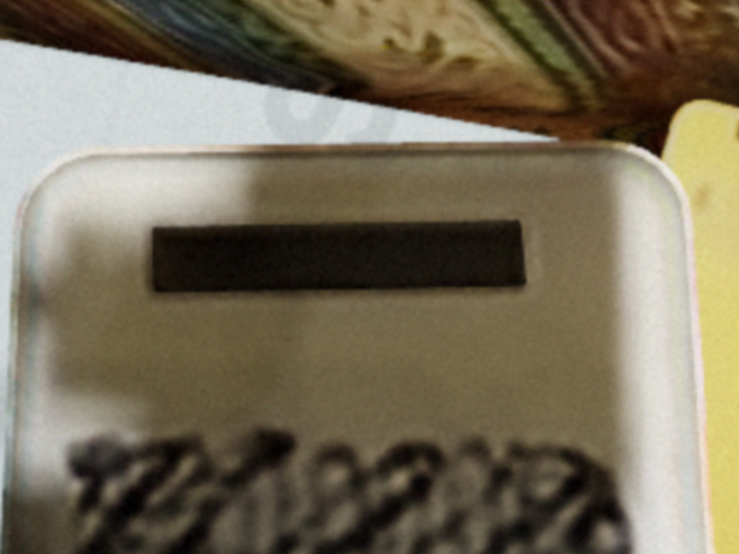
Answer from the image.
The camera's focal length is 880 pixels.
**farther from camera: the surface at (x=730, y=298) or the surface at (x=263, y=532)?**
surface at (x=730, y=298)

**Find the distance between the surface at (x=38, y=265) and the surface at (x=263, y=532). (in centimeters) Digits only.**
3.6

**Tell me if the surface at (x=250, y=502) is farther away than the surface at (x=143, y=138). Answer yes or no.**
No.

